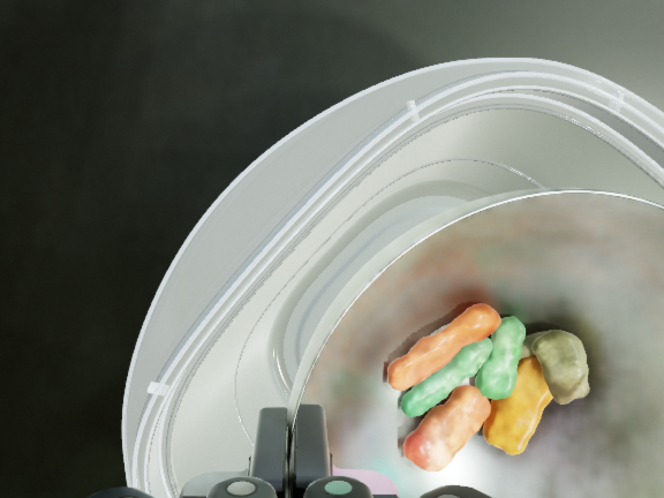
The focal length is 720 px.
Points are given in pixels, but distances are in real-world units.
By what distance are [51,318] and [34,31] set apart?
3.75 inches

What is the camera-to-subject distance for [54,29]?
22.9 centimetres

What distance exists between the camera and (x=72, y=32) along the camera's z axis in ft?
0.752

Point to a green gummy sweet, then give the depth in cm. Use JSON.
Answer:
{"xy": [417, 398], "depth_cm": 21.3}

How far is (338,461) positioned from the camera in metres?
0.200

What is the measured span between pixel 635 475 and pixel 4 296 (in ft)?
0.681

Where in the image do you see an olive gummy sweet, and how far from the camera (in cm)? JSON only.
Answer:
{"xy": [568, 351], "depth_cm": 21.1}

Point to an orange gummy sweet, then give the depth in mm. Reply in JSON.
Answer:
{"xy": [455, 417], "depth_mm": 216}

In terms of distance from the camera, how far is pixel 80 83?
0.762 feet

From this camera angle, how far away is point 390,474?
0.213 m

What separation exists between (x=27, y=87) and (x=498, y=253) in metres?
0.158

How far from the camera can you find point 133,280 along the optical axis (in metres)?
0.245

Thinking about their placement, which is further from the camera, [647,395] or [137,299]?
[137,299]

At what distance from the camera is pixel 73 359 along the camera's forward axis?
248 mm

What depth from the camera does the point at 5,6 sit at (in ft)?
0.743

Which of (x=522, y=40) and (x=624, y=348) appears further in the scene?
(x=522, y=40)

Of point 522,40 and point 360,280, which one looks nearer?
point 360,280

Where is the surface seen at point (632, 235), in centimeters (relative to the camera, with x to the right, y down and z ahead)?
(7.6, -0.3, 18.6)

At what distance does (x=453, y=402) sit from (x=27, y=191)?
0.154 m

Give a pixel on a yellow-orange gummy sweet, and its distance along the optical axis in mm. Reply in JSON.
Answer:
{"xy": [511, 425], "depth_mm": 217}

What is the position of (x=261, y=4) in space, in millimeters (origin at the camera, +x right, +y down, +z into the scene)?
(-23, -79, 231)
